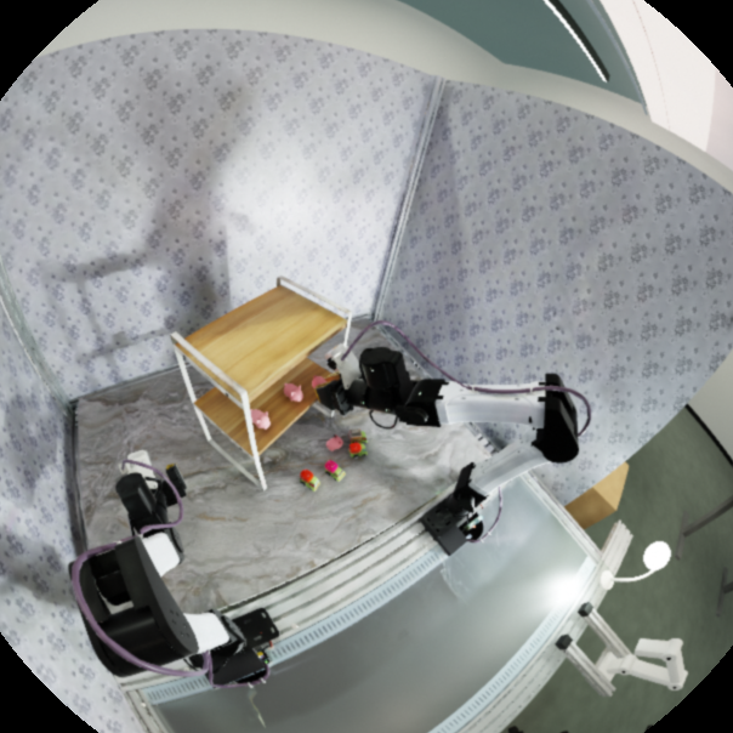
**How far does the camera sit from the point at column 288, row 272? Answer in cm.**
92.7cm

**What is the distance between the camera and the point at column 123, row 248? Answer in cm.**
56.3cm

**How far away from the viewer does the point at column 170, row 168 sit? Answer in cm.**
51.5cm

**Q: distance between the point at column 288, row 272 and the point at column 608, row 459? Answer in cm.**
107.4cm

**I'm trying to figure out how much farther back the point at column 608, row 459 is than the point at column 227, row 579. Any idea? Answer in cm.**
12.6cm

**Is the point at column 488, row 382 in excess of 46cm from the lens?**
yes

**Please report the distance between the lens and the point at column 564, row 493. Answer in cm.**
76.8cm

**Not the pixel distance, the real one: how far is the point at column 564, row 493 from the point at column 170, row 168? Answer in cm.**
135.9cm

